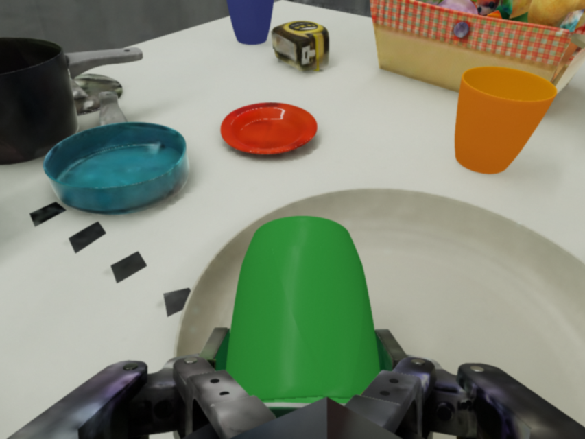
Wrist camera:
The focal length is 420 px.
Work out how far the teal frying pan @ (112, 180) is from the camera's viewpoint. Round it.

37cm.

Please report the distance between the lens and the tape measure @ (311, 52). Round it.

57cm.

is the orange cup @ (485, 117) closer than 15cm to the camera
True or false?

False.

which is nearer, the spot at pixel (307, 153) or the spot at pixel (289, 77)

The spot at pixel (307, 153).

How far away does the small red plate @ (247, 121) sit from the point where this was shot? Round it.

46cm.

